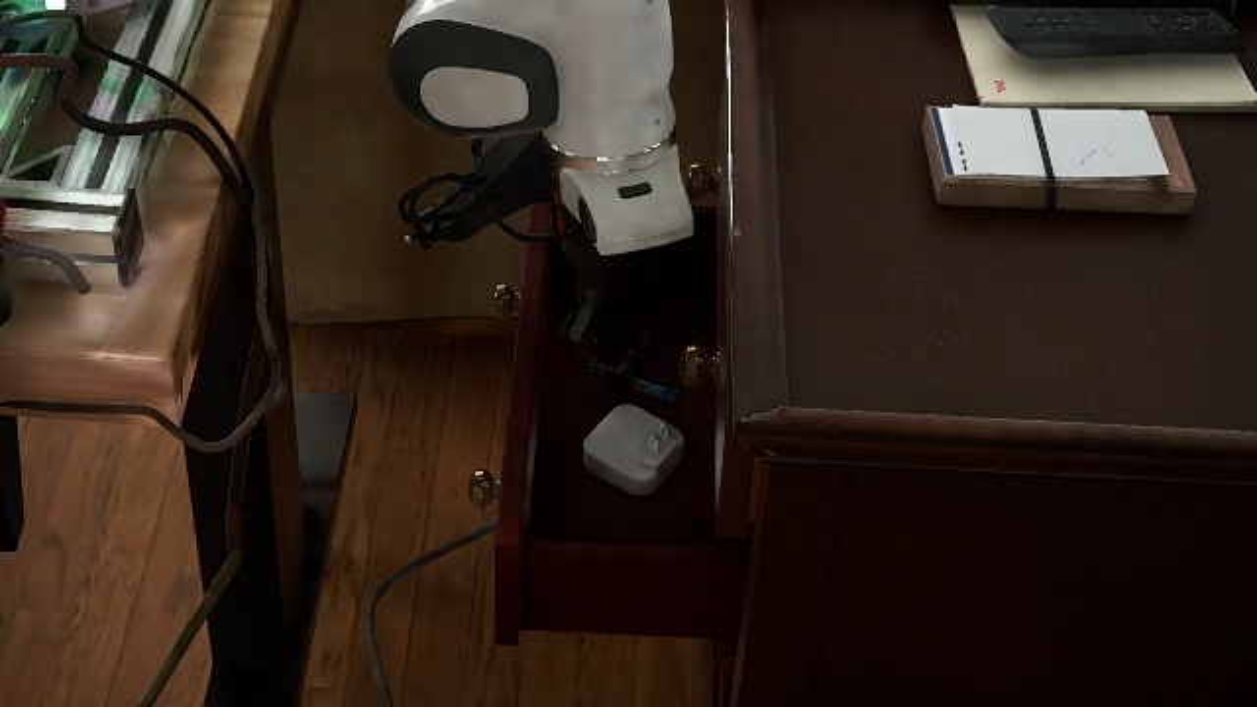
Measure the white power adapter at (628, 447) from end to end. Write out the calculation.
Physical size ~ 6.2 cm
Edge pixels: (595, 429), (671, 471)
Size in the image = sqrt((671 - 595)**2 + (471 - 429)**2) = 87 px
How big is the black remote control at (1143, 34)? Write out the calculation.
Physical size ~ 17.4 cm
Edge pixels: (997, 34), (1239, 34)
Size in the image = 1239 - 997 = 242 px
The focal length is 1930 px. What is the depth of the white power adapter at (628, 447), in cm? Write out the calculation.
Depth = focal length * physical size / size in the image = 1930 * 6.2 / 87 = 137.5 cm
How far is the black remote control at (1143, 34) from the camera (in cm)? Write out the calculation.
Depth = focal length * physical size / size in the image = 1930 * 17.4 / 242 = 138.8 cm
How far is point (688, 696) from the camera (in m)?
1.748
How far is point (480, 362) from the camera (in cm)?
205.3
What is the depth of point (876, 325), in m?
1.129
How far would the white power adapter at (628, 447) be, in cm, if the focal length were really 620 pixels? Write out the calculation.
Depth = focal length * physical size / size in the image = 620 * 6.2 / 87 = 44.2 cm
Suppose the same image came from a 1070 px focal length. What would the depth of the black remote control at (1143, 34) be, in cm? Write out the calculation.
Depth = focal length * physical size / size in the image = 1070 * 17.4 / 242 = 76.9 cm
